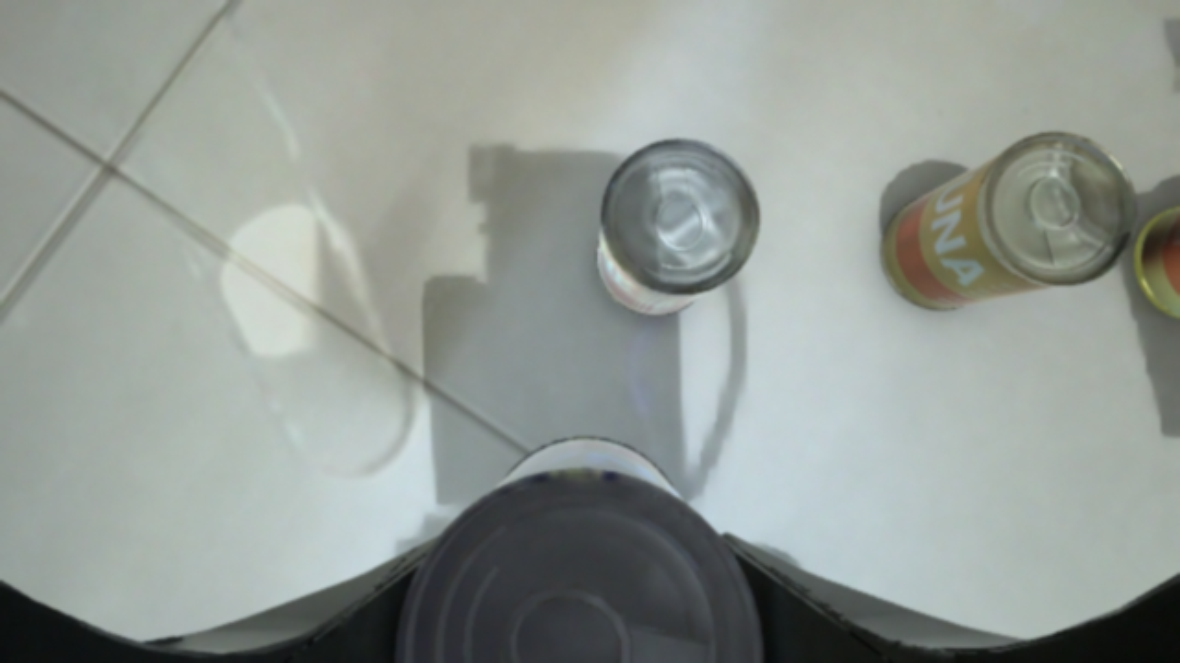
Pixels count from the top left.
Prompt: The silver top small can at <670, 242> width? Measure in cm. Reply in plain English.
Response: About 5.3 centimetres, judging by the image.

